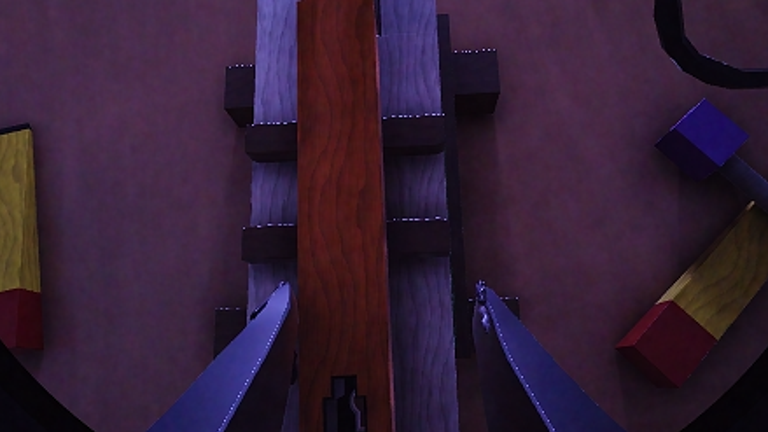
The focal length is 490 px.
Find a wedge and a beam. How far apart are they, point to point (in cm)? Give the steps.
Wedge: at (691, 306), depth ≈ 22.4 cm
Beam: at (338, 105), depth ≈ 15.6 cm
Difference in the image plane ≈ 17.1 cm
Depth difference = 22.4 - 15.6 = 6.8 cm
Distance = √(difference in the image plane² + depth difference²) = √(17.1² + 6.8²) = 18.4 cm
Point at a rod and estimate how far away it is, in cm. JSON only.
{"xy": [707, 126], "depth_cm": 23.7}
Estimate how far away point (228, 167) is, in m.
0.27
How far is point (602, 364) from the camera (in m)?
0.23
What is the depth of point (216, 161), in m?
0.27
